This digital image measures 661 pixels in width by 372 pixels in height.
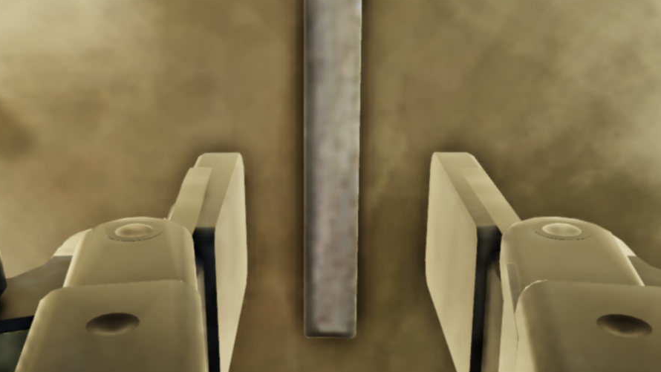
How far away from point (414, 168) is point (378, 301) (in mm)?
25

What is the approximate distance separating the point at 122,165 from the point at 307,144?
0.107ft

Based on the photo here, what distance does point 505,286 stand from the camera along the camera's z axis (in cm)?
7.6

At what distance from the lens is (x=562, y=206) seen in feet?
0.459

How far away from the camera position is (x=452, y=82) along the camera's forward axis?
0.134 metres

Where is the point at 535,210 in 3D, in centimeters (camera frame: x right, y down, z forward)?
(3.5, 0.4, 14.0)

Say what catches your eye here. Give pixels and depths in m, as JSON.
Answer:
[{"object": "thin stick", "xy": [337, 255], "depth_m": 0.134}]

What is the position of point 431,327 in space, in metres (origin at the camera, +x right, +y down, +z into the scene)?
(0.018, 0.025, 0.146)

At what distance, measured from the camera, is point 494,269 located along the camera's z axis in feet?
0.293

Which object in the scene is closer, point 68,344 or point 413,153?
point 68,344

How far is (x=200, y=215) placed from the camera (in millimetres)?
95

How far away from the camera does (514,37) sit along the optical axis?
13.2 centimetres

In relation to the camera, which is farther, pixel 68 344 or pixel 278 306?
pixel 278 306

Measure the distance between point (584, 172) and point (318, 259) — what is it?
0.047 meters

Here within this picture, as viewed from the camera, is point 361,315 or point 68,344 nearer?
point 68,344

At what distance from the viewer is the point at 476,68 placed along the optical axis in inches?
5.26

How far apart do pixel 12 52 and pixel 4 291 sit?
0.204 feet

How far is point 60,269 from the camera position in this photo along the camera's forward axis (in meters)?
0.088
